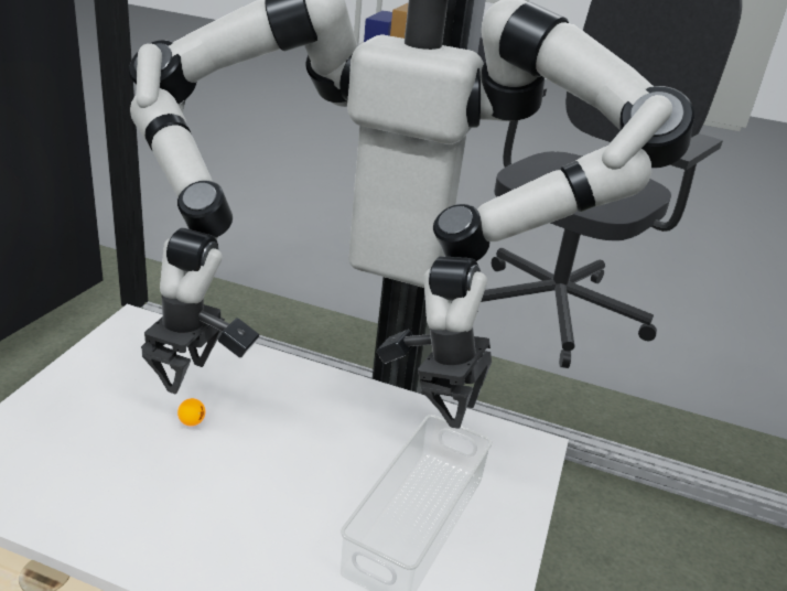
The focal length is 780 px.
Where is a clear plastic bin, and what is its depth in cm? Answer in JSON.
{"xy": [422, 503], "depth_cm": 105.5}
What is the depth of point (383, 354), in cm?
108.1
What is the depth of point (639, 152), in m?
0.980
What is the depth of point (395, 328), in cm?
160.7
